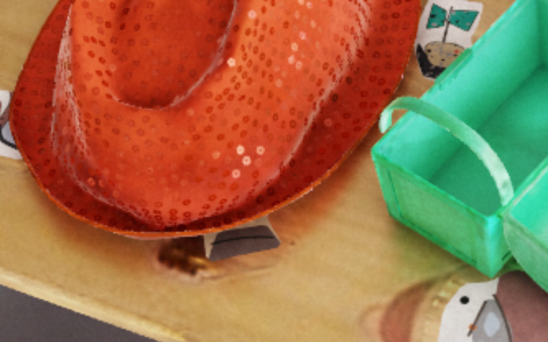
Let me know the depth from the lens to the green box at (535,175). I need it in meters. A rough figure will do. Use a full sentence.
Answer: Relative to the camera, the green box at (535,175) sits at a depth of 1.5 meters.
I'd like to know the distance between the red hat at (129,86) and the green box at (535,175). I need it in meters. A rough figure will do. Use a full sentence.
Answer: The vector from the red hat at (129,86) to the green box at (535,175) has a length of 0.2 meters.
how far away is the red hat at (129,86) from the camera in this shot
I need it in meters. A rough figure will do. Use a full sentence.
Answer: The distance from the camera to the red hat at (129,86) is 1.6 meters.
